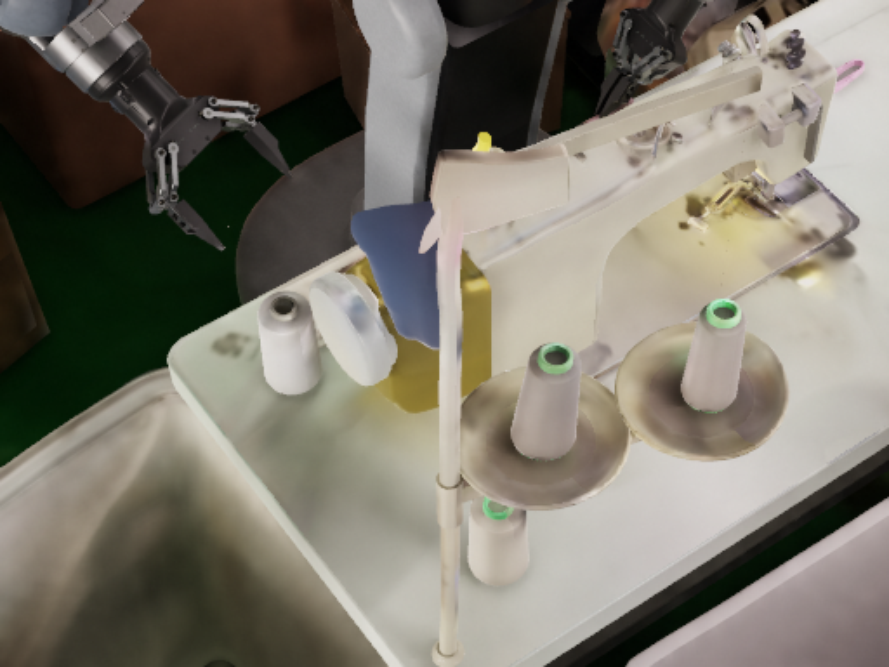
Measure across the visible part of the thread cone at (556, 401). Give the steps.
True span ≈ 4.7 cm
Edges: (519, 399), (577, 403)
Span in pixels = √((577 - 519)² + (403 - 399)²) = 58 px
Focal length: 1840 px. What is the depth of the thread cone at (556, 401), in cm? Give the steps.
Depth = focal length · true span / span in pixels = 1840 · 4.7 / 58 = 149.1 cm
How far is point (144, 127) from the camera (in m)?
1.69
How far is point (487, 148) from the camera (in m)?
1.25
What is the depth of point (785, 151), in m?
1.95
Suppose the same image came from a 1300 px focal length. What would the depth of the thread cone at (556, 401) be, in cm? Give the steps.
Depth = focal length · true span / span in pixels = 1300 · 4.7 / 58 = 105.3 cm
